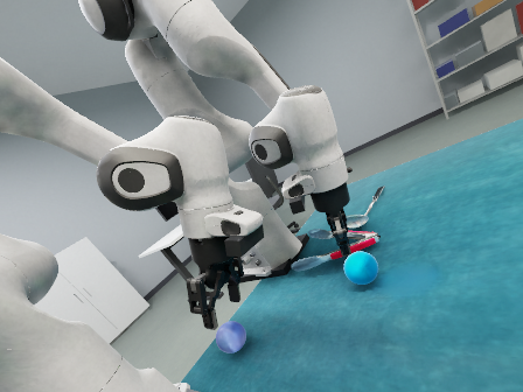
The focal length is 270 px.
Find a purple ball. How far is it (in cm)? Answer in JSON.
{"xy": [229, 342], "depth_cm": 51.5}
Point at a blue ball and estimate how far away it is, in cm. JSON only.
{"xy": [362, 264], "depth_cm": 47.5}
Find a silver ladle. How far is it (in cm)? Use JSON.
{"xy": [353, 221], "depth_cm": 68.2}
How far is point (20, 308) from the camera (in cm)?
31.2
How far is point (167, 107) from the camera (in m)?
0.609
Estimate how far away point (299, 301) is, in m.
0.576
